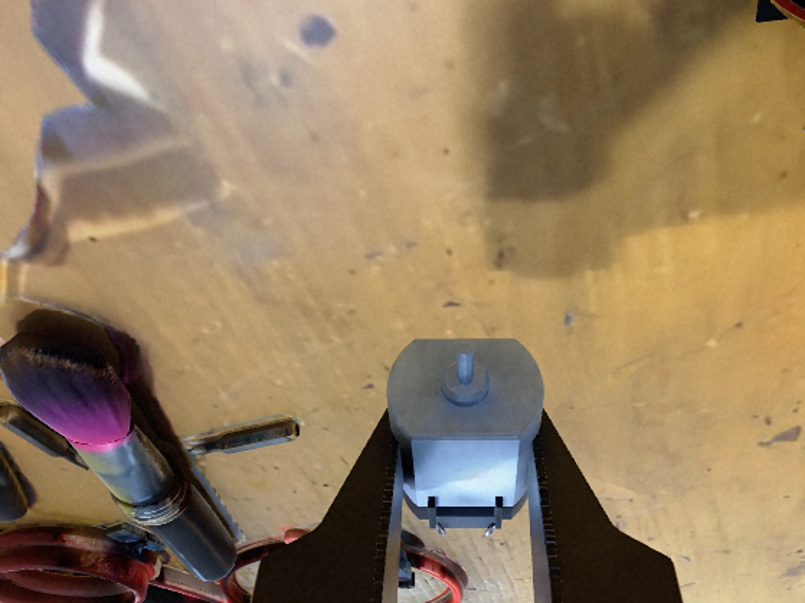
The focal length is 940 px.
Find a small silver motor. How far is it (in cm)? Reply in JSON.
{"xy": [496, 410], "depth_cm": 11.7}
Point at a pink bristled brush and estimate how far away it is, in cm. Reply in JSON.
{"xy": [153, 497], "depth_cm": 20.7}
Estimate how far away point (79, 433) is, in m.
0.181
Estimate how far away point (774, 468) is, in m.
0.224
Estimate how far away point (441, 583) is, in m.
0.290
